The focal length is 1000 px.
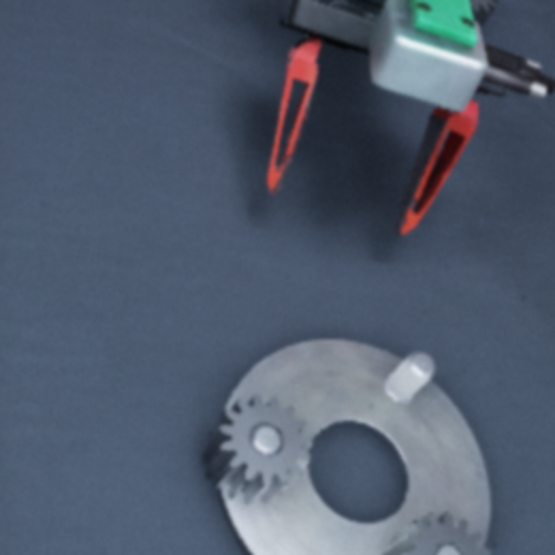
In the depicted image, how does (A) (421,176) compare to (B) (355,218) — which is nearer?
(A) (421,176)

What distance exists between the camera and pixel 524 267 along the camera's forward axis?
57.7cm

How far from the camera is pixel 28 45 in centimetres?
53.7

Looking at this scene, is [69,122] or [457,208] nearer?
[69,122]

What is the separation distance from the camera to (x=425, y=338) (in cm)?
52.6

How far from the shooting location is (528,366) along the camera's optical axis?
1.772 ft

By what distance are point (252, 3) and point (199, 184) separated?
5.85 inches

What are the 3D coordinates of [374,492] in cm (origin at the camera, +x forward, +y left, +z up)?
(46.7, -4.6, -10.1)

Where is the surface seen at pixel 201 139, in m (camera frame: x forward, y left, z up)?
(0.544, 0.041, 0.074)

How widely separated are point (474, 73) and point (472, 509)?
20.2 cm

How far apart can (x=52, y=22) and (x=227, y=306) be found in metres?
0.19

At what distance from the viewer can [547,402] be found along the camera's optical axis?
0.53 meters

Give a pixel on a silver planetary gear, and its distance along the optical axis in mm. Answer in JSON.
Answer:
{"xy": [415, 551], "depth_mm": 420}

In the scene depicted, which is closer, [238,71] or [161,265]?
[161,265]

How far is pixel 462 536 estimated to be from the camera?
432mm

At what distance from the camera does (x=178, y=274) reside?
49.4 centimetres

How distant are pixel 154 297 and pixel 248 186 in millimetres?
92

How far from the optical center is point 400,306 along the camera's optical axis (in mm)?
531
